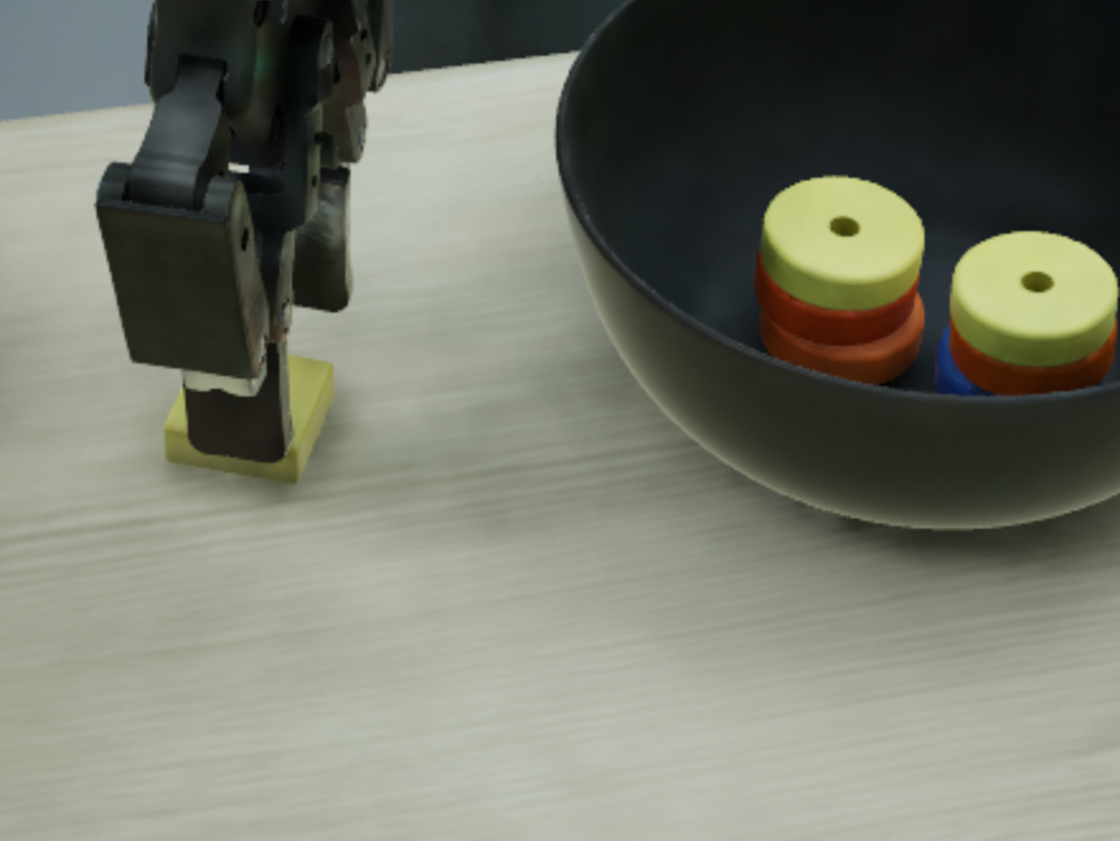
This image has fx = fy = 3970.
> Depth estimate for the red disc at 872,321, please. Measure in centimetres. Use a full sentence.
The red disc at 872,321 has a depth from the camera of 89.1 cm.
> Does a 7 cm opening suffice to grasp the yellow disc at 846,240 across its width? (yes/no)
yes
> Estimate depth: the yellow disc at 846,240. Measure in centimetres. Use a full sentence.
The picture puts the yellow disc at 846,240 at a depth of 89.0 cm.
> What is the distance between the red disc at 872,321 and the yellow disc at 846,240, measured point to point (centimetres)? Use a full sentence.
The vector from the red disc at 872,321 to the yellow disc at 846,240 has a length of 1.9 cm.
